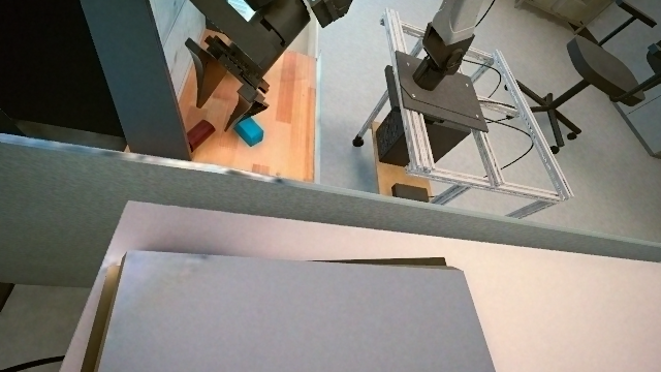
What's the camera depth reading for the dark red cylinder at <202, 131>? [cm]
Estimated at 43.4 cm.

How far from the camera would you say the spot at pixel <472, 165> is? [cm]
The depth is 152.9 cm.

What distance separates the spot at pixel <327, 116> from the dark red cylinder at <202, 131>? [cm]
About 96.3 cm, straight-line.

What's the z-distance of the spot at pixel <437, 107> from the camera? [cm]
60.6 cm from the camera.

